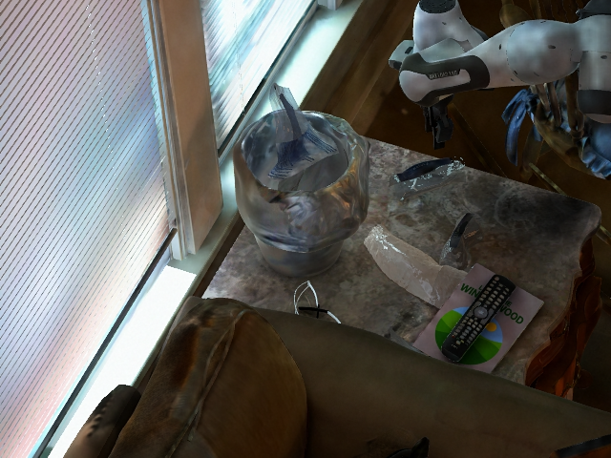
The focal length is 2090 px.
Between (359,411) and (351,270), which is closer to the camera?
(359,411)

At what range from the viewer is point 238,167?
391.7 centimetres

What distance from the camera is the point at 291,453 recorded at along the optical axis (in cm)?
362.8

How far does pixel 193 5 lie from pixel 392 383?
0.779m

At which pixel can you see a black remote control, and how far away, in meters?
(484, 304), 3.948 meters

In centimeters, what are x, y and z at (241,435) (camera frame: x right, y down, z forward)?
(-10.9, 34.9, 352.7)

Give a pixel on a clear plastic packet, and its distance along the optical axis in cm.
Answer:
[466,233], 407.1 cm

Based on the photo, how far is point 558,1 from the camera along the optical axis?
14.984 feet

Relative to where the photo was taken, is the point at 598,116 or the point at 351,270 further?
the point at 351,270

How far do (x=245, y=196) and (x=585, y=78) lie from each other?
2.452ft

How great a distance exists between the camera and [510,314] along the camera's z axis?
3.966m

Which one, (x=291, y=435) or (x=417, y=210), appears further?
(x=417, y=210)

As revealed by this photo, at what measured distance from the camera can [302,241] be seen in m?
3.885

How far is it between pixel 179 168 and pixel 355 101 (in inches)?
45.54

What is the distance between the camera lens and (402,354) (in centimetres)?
376.7

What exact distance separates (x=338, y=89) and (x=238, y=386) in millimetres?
1558

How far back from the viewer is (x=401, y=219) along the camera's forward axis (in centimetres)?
415.5

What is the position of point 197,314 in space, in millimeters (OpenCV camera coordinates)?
(-188, 148, 3617)

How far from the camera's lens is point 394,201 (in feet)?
13.740
